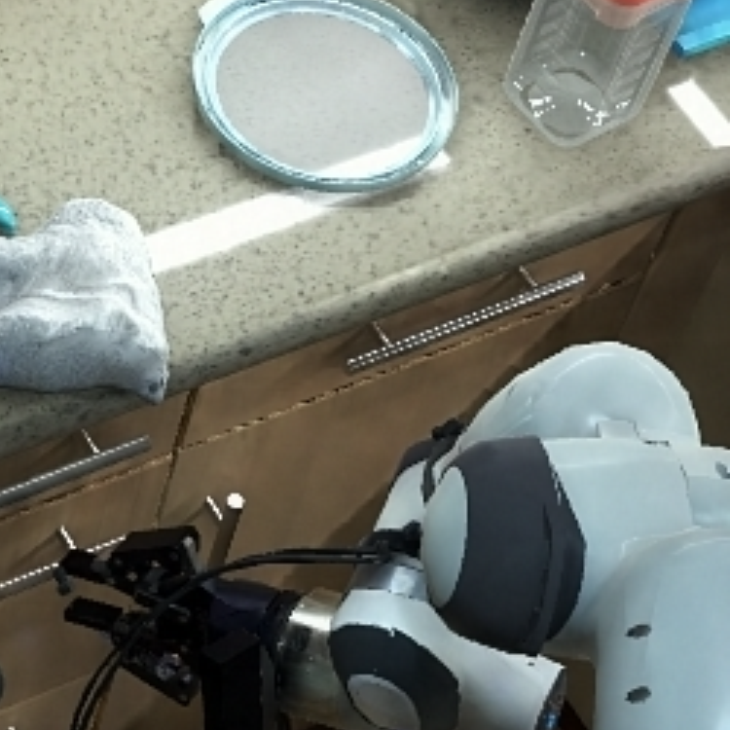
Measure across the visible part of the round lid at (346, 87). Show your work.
Physical span ≈ 18.9 cm
Edge pixels: (192, 87), (454, 87)
Span in the image = 454 − 192 = 262 px
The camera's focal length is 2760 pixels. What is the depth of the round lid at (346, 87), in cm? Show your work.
Depth = focal length × physical span ÷ span in the image = 2760 × 18.9 ÷ 262 = 199.1 cm
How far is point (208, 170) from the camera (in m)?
1.885
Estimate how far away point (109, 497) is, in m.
1.956
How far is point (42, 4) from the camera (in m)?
1.954
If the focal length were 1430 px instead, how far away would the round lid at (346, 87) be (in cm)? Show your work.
Depth = focal length × physical span ÷ span in the image = 1430 × 18.9 ÷ 262 = 103.2 cm
